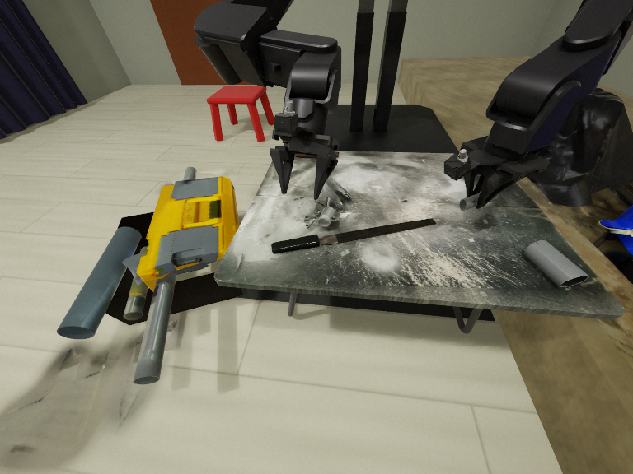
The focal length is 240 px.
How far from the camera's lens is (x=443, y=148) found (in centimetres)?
84.2

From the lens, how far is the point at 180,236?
23.68 inches

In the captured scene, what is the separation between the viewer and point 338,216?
470 mm

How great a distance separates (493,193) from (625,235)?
1.498ft

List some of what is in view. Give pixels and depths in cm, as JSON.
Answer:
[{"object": "wide pipe", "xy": [96, 289], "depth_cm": 53.2}, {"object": "long gray pipe", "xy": [152, 364], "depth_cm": 43.6}, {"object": "red stool", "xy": [244, 91], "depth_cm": 142.4}]

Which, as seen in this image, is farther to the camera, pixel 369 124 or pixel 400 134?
pixel 369 124

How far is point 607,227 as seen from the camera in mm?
534

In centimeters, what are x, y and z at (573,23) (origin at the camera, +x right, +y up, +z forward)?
(31.0, 25.8, 29.1)

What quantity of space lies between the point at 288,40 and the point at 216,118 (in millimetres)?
1217

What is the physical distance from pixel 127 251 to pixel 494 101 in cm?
82.9

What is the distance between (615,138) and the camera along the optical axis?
0.683 m

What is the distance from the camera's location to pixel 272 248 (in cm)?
43.5

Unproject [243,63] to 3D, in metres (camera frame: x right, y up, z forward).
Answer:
(-0.141, 0.335, 0.465)

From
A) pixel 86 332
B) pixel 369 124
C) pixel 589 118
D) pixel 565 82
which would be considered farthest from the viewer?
pixel 369 124

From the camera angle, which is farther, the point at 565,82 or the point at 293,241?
the point at 293,241

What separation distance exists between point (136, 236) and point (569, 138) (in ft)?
4.280

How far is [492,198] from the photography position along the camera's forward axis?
0.420 meters

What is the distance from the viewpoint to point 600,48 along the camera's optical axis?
270 mm
